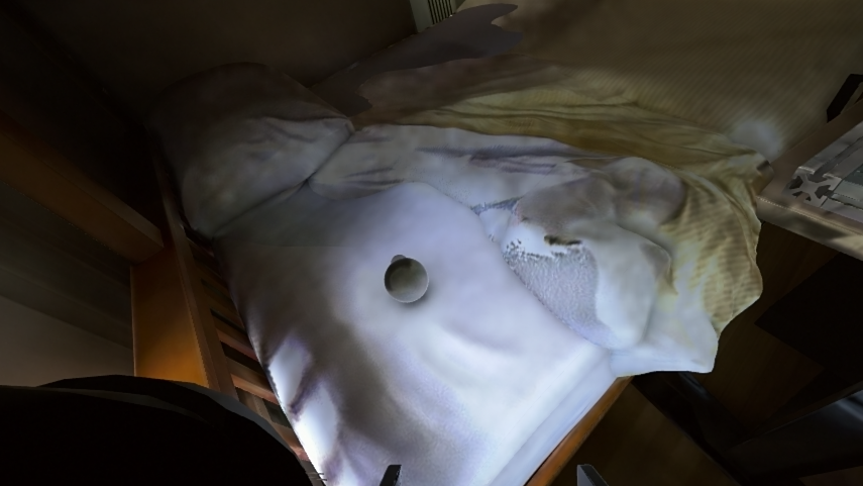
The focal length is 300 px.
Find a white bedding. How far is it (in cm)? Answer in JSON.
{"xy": [512, 389], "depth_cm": 33.0}
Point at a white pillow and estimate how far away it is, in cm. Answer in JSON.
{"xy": [256, 148], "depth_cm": 68.2}
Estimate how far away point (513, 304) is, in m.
0.381
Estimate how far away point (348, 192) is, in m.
0.665
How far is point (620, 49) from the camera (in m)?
0.708
